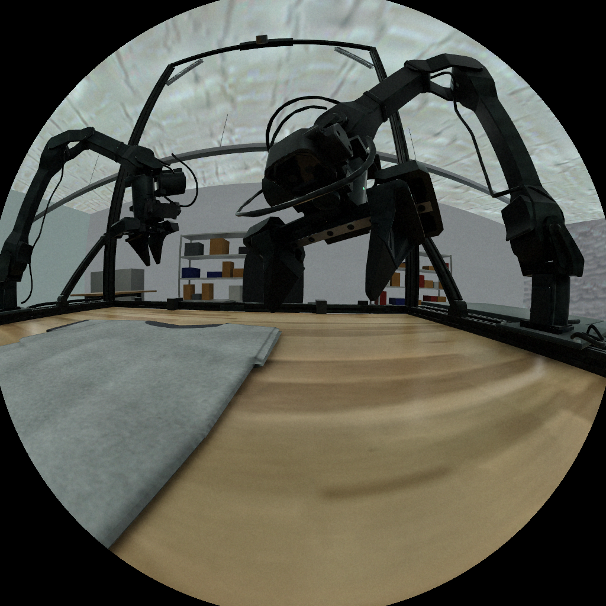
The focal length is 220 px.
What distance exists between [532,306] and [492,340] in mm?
81

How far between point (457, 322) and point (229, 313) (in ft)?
1.465

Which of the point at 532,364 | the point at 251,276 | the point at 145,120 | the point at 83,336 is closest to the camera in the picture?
the point at 532,364

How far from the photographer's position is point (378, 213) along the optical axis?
129 millimetres

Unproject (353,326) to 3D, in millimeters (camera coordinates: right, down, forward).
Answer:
(78, 37, 330)

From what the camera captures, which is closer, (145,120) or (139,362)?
(139,362)

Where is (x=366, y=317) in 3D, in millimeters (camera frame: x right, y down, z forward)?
(132, 30, 435)

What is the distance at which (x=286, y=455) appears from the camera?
0.067m

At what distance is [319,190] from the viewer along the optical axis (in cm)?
12.1

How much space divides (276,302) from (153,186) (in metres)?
0.443

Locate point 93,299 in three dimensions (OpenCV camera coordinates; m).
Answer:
(-0.658, -0.012, 0.454)

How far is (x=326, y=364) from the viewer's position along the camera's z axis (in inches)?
6.63

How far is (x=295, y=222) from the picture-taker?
7.63 inches

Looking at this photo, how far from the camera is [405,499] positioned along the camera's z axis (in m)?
0.041

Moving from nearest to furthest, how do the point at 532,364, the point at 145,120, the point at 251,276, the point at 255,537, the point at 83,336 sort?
the point at 255,537
the point at 532,364
the point at 83,336
the point at 145,120
the point at 251,276

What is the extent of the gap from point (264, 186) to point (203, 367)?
0.226 meters

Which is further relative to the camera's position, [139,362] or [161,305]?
[161,305]

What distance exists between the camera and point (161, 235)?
0.399 m

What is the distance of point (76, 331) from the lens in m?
0.172

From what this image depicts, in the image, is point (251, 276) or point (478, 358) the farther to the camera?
point (251, 276)

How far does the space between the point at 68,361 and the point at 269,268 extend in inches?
7.75

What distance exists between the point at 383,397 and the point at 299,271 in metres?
0.145

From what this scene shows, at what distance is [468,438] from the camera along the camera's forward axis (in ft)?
0.199
